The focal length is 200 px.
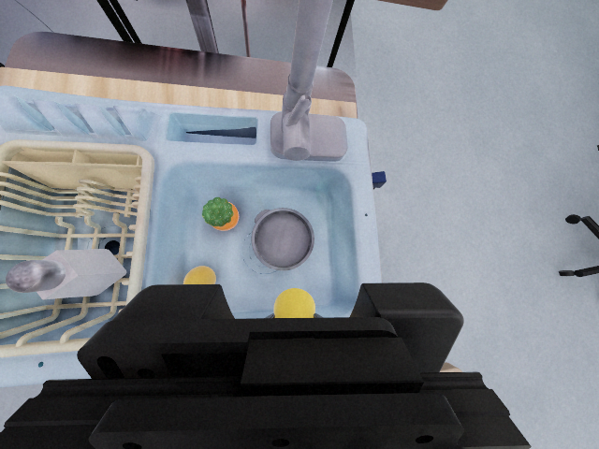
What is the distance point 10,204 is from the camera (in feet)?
0.60

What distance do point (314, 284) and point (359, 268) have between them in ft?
0.23

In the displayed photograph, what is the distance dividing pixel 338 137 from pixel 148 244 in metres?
0.23

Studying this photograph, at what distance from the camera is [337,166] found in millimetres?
239

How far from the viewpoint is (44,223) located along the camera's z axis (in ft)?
0.71

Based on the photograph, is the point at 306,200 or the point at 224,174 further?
the point at 306,200

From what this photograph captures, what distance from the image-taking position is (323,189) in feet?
0.93

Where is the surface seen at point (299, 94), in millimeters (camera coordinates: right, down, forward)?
(0, -109, 170)

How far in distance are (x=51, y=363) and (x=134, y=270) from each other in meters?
0.09

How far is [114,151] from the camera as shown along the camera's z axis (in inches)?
7.76

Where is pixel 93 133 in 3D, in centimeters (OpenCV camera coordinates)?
(-20.3, -9.0, 19.9)

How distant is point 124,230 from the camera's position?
23.3 cm

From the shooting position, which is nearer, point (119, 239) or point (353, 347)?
point (353, 347)

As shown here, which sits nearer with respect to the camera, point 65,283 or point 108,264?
point 65,283

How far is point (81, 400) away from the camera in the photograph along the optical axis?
0.03 metres

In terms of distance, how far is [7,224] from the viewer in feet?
0.61

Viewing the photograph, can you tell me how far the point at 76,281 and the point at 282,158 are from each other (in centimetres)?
21.9
